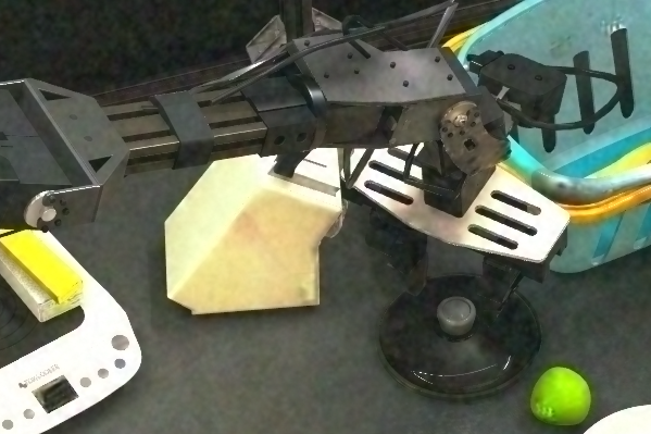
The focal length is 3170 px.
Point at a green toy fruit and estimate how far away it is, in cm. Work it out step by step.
Position in the image: (572, 406)
Endpoints: (533, 389), (590, 403)
Apparent size = sqrt((590 - 533)^2 + (403 - 389)^2) = 59 px
Real size ≈ 3.9 cm
Distance = focal length * real size / apparent size = 3170 * 3.9 / 59 = 209.5 cm
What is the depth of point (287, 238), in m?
2.172
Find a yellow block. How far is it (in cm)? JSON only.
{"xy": [36, 259], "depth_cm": 219.7}
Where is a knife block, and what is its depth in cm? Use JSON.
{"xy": [250, 238], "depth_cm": 217.2}
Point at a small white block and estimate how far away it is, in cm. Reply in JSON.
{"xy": [12, 276], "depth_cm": 220.8}
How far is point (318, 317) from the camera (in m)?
2.227
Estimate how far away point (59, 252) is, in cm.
224.1
